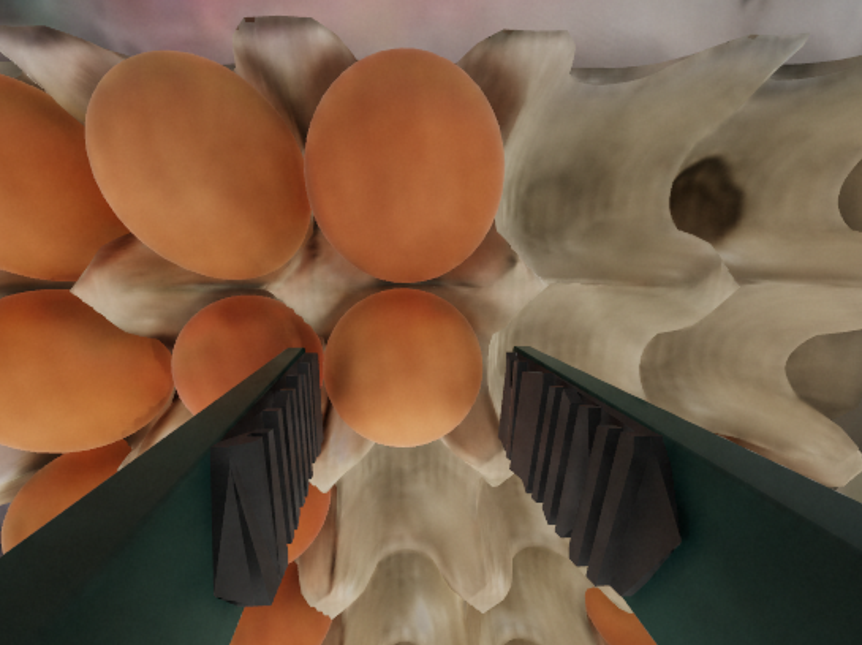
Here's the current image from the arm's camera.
The real-world width of the brown egg at (429, 369) is close to 41 mm.
Measured from the camera, the brown egg at (429, 369) is 72 mm away.
